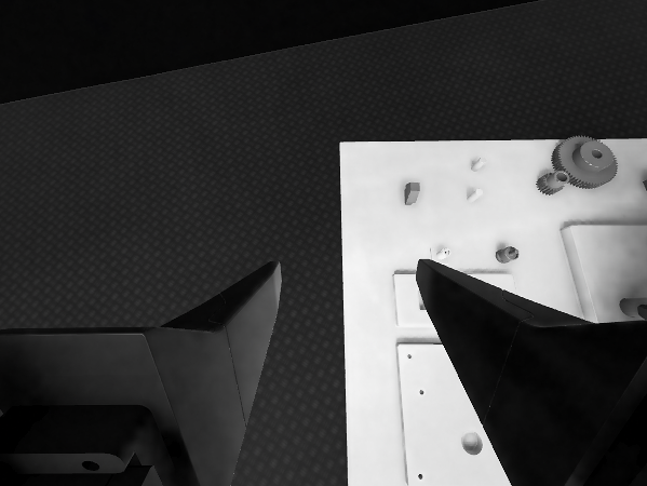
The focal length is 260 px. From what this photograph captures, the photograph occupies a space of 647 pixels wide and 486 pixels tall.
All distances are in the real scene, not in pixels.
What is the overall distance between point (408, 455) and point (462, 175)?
0.918 feet

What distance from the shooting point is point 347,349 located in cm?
25.1

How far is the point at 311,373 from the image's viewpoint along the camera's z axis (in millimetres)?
252

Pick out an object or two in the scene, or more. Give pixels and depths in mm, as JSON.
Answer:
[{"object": "small grey gear", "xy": [549, 188], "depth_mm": 287}, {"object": "large grey gear", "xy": [575, 151], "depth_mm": 295}]

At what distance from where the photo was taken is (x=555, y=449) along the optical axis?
0.180 feet

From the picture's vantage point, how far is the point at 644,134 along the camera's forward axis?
0.324 metres

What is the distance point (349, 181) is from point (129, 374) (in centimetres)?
28.1

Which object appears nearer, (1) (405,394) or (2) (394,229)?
(1) (405,394)

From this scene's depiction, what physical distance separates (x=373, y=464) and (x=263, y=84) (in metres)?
0.436

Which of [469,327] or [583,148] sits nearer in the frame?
[469,327]

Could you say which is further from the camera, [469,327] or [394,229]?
[394,229]

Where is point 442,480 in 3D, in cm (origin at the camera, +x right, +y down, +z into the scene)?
(9.6, 19.1, 21.7)

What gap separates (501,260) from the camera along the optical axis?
271 millimetres

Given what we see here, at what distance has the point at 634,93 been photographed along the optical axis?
0.341 metres

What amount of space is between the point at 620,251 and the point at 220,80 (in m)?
0.494

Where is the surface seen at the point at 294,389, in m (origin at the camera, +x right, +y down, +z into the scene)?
(-0.028, 0.137, 0.248)

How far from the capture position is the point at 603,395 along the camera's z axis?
4.6cm

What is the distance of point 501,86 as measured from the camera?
345 mm
